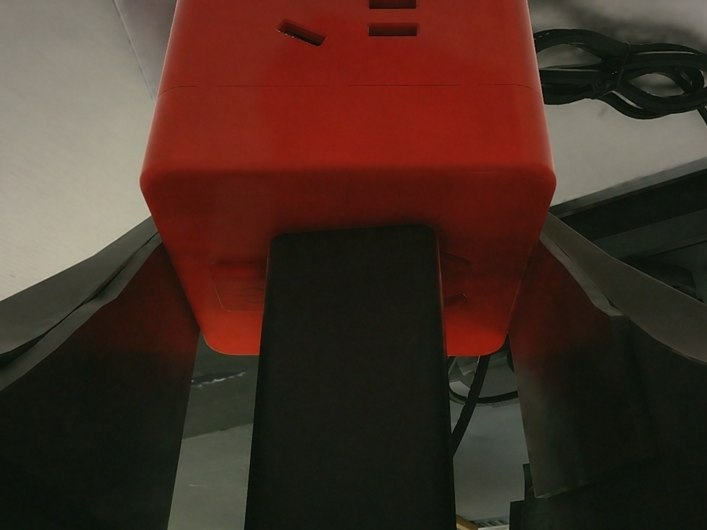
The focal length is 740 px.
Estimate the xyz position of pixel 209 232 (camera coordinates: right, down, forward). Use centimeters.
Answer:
(-2.2, -0.5, 11.4)

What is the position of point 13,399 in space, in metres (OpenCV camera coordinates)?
(-0.033, 0.013, 0.071)

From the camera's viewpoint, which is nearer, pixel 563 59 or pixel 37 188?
pixel 563 59

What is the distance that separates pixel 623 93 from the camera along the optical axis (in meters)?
0.20

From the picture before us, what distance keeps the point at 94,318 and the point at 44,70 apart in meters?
0.16

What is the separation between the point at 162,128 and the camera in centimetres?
10.6

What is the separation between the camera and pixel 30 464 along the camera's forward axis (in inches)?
2.96

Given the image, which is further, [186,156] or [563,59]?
[563,59]

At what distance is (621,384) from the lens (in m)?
0.08

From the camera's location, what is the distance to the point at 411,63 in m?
0.11

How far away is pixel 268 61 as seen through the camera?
4.42 inches

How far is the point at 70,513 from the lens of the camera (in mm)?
93

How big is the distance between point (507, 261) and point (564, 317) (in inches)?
0.67

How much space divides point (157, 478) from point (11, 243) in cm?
21.3

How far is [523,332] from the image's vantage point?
0.13 m

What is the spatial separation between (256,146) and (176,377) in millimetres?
48

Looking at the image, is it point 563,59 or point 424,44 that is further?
point 563,59
